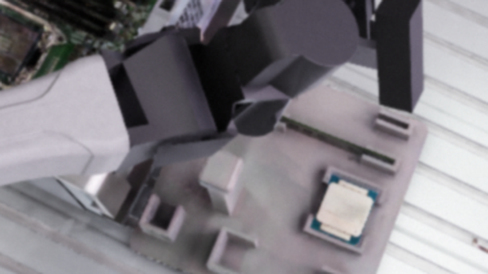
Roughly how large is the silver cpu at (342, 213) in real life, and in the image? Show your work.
Real span ≈ 5.2 cm
Edges: (333, 236), (355, 183)
Span in the image = √((355 − 333)² + (236 − 183)²) = 57 px
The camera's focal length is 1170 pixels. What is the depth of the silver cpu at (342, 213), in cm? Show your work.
Distance = focal length × real span / span in the image = 1170 × 5.2 / 57 = 106.7 cm
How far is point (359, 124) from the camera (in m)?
1.10
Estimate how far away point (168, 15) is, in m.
0.95
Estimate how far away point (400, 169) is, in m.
1.08
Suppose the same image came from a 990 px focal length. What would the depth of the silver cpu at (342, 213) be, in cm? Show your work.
Distance = focal length × real span / span in the image = 990 × 5.2 / 57 = 90.3 cm
